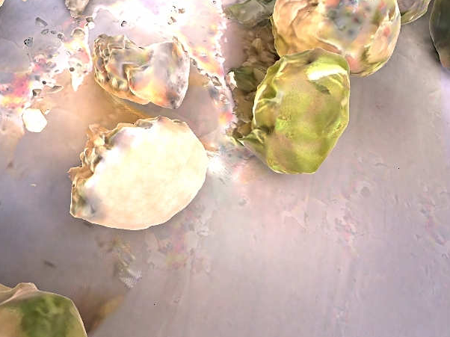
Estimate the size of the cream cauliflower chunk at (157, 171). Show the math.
Actual size: about 12.0 cm
Edge pixels: (72, 182), (207, 165)
Size in the image = sqrt((207 - 72)^2 + (182 - 165)^2) = 136 px
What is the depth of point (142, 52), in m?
0.325
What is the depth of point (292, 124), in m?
0.351
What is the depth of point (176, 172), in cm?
26.7
